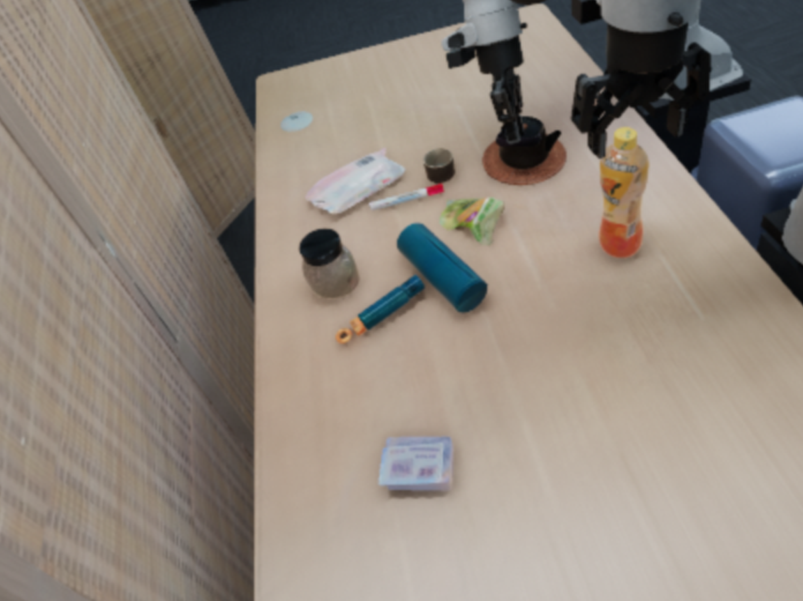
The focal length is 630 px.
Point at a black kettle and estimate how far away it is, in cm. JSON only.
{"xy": [540, 148], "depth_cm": 115.8}
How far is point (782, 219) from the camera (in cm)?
96.9
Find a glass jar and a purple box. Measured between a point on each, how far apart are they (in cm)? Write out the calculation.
Glass jar: at (318, 281), depth ≈ 100.7 cm
Purple box: at (399, 462), depth ≈ 79.0 cm
Difference in the image plane ≈ 24.5 cm
Depth difference = 100.7 - 79.0 = 21.7 cm
Total distance = √(difference in the image plane² + depth difference²) = √(24.5² + 21.7²) = 32.7 cm
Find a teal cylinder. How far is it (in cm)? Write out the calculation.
Position in the image: (424, 256)
Edges: (404, 229), (479, 304)
Size in pixels = √((479 - 404)² + (304 - 229)²) = 106 px
True size ≈ 18.0 cm
Distance = focal length × true size / size in pixels = 630 × 18.0 / 106 = 107.0 cm
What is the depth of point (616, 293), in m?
0.95
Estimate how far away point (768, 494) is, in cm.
71.3
